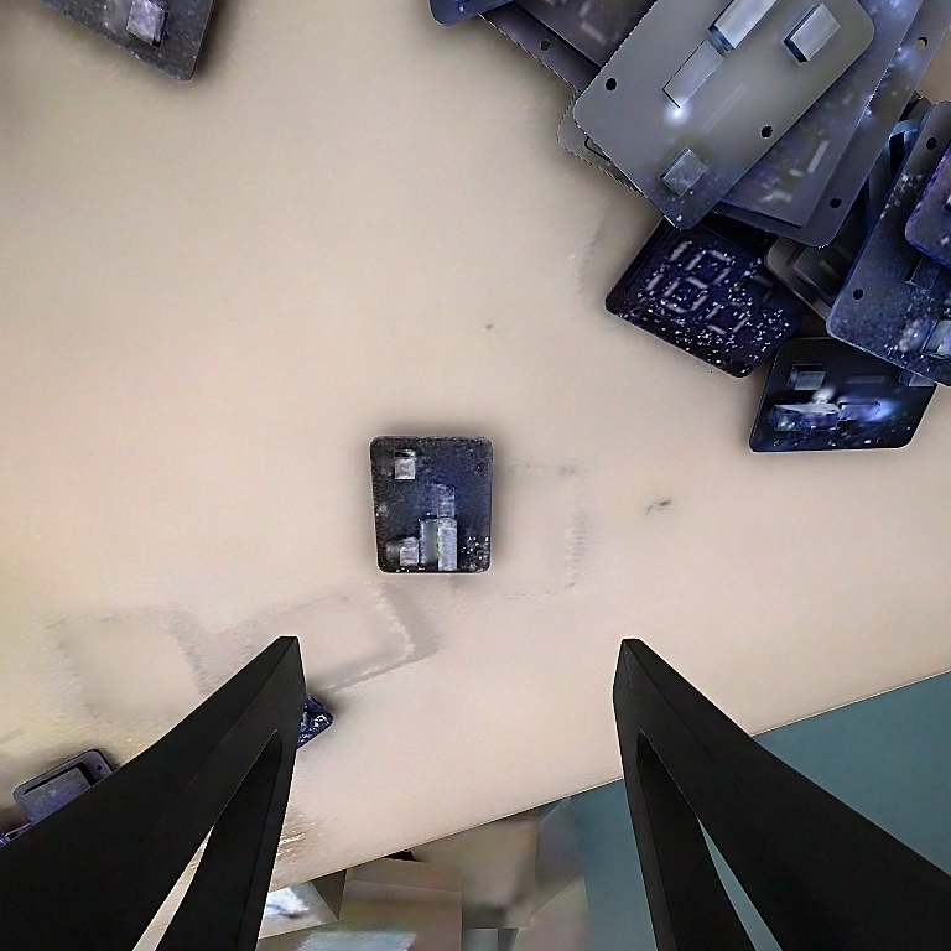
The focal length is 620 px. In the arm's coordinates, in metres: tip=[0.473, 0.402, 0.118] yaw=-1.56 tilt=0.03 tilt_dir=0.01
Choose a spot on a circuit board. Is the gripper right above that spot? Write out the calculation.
Circuit board: pixel (726, 69)
Where the gripper would land: (461, 477)
Offset right in the picture ≈ 0.046 m
Offset up in the picture ≈ 0.093 m
Picture right, in the arm's axes = (cos(yaw), sin(yaw)) = (cos(-1.56), sin(-1.56)) = (0.011, -1.000)
Picture up, in the arm's axes = (-sin(yaw), cos(yaw)) = (1.000, 0.011)
Move = offset right × picture right + offset up × picture up = 0.046 × (0.011, -1.000) + 0.093 × (1.000, 0.011) = (0.094, -0.045) m
Target = tip + move = (0.473, 0.402) + (0.094, -0.045) = (0.567, 0.357) m
Length of the move = √(0.094² + (-0.045)²) = 0.104 m
Lined up (within 0.02 m)? 0.104 ≥ 0.02, so no
